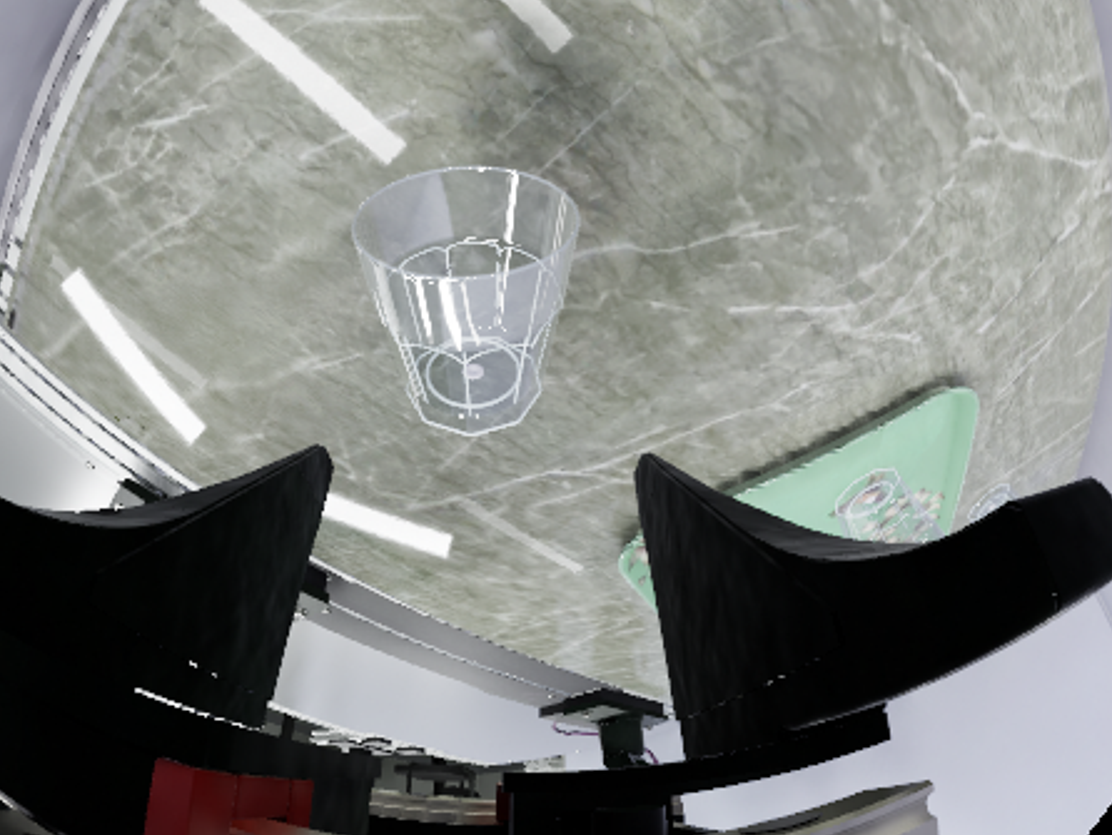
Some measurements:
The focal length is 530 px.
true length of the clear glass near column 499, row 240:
4.4 in
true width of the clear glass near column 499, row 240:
2.7 in
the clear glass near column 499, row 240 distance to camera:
9.2 in
